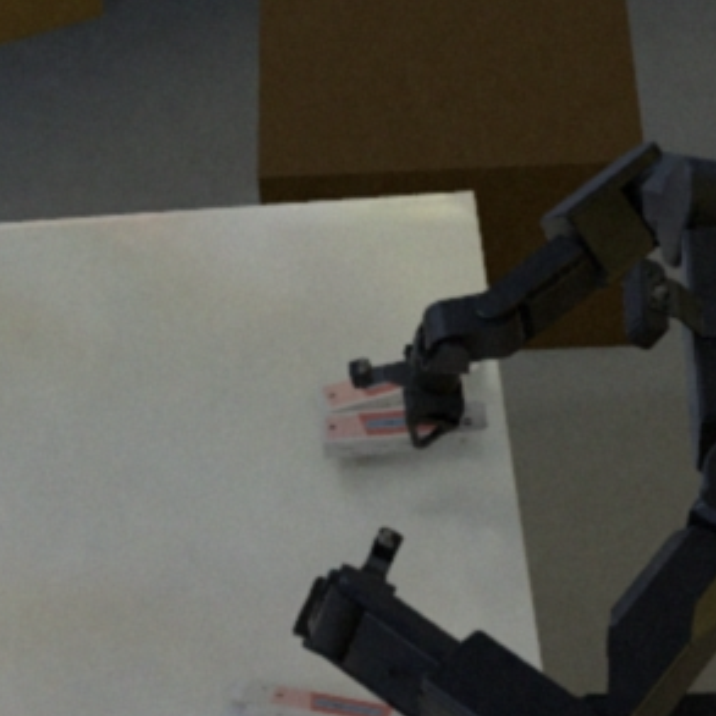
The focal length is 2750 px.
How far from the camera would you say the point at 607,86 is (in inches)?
171.24

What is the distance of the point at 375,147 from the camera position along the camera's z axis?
428.4cm

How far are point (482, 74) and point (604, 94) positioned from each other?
19.8 cm

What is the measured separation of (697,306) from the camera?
2.79 m

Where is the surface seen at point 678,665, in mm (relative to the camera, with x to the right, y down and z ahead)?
(292, 281, 2536)

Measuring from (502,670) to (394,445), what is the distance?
0.87m

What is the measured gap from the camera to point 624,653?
8.337 ft

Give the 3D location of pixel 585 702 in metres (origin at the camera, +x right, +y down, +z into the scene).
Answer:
(0.205, 0.311, 2.504)

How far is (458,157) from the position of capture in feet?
13.98

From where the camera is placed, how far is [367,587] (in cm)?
262.5

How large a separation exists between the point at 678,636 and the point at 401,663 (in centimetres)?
25.6

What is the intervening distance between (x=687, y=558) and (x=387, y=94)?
1867 millimetres

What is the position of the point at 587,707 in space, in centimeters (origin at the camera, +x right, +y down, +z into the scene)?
(20.5, 31.1, 247.5)

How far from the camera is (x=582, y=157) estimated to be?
4.25 meters

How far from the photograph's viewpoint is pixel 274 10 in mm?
4503

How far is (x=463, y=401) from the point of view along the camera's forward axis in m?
3.29

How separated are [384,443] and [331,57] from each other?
4.009ft
